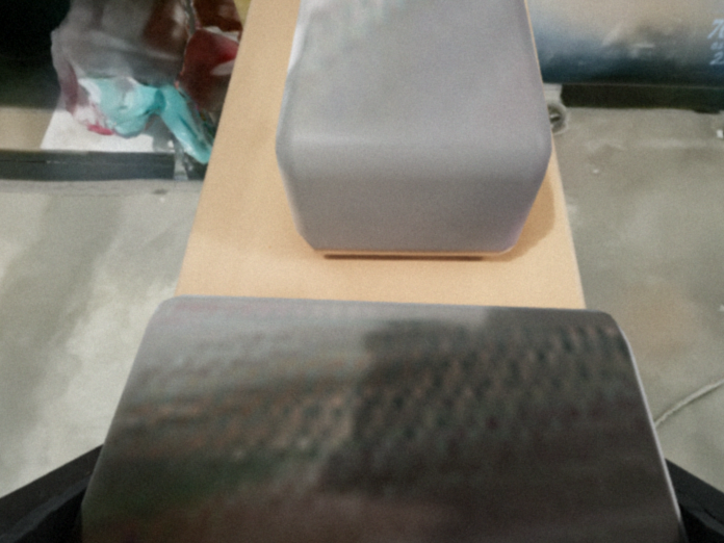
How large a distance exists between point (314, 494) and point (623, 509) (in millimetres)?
40

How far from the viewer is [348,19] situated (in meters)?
0.128

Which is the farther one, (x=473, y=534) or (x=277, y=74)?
(x=277, y=74)

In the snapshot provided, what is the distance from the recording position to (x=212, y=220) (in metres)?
0.160

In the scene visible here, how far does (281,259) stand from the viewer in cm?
15.1

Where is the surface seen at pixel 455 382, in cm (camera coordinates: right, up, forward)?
(1.4, -1.7, 6.6)

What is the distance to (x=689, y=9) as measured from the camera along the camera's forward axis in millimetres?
968

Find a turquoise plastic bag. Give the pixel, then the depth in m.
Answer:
(175,110), 0.879 m

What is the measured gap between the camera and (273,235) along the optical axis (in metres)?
0.156

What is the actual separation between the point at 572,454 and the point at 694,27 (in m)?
1.303

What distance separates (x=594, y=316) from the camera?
0.072 metres

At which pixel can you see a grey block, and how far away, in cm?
(413,144), 10.7 cm

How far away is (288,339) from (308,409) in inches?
0.47

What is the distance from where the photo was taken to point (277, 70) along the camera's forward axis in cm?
19.4

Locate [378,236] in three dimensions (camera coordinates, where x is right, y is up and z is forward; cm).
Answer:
(0.5, 1.0, 13.2)

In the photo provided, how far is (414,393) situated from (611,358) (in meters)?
0.031

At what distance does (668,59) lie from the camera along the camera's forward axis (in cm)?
103.5

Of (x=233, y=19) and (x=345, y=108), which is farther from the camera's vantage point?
(x=233, y=19)

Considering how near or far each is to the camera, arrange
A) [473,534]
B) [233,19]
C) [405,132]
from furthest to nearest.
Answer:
[233,19] > [405,132] > [473,534]
